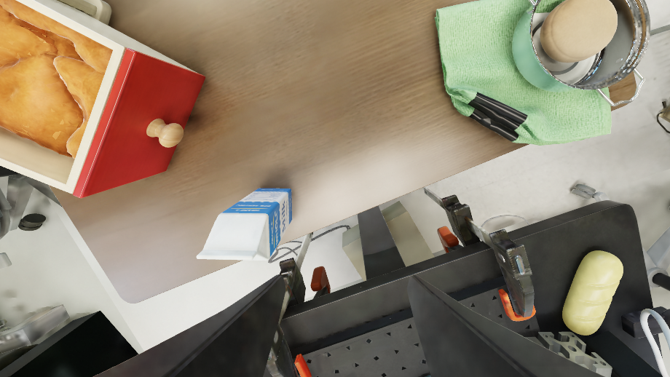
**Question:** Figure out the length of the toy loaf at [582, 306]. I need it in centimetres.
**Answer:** 9.8 centimetres.

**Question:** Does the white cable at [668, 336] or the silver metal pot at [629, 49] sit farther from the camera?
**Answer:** The silver metal pot.

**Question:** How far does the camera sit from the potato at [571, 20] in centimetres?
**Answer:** 18.0 centimetres.

